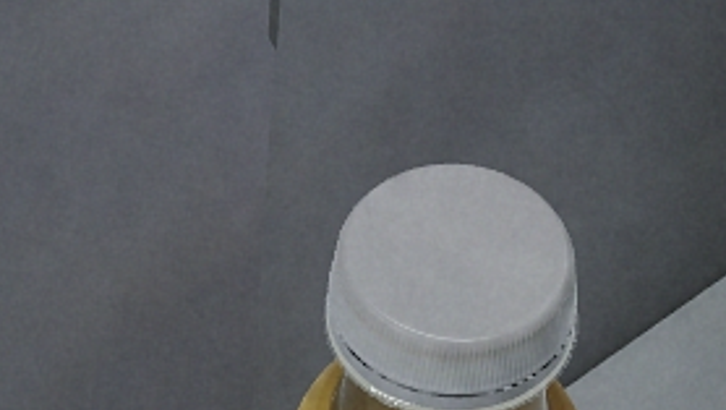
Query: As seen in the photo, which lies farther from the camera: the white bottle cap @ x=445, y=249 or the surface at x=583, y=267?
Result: surface at x=583, y=267
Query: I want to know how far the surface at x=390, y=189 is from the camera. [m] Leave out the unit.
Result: 0.664
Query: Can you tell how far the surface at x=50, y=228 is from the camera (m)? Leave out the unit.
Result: 0.688
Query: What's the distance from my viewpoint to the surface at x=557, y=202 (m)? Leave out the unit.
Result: 0.820
